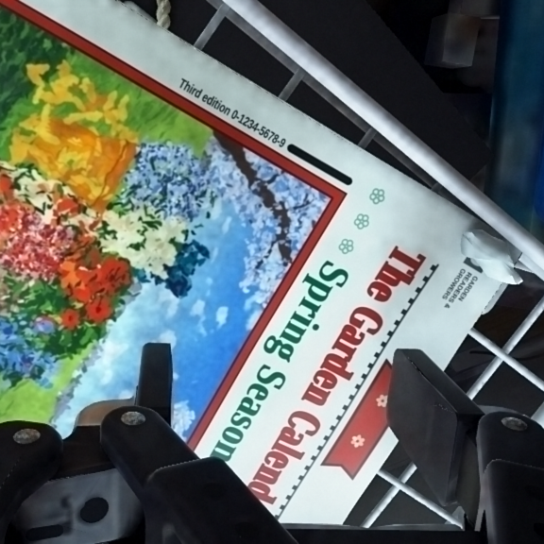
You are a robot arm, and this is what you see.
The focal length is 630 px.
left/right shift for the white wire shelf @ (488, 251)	2 inches to the right
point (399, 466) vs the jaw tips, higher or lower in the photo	lower
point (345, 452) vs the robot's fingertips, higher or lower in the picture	lower
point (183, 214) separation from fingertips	2 inches
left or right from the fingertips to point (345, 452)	right
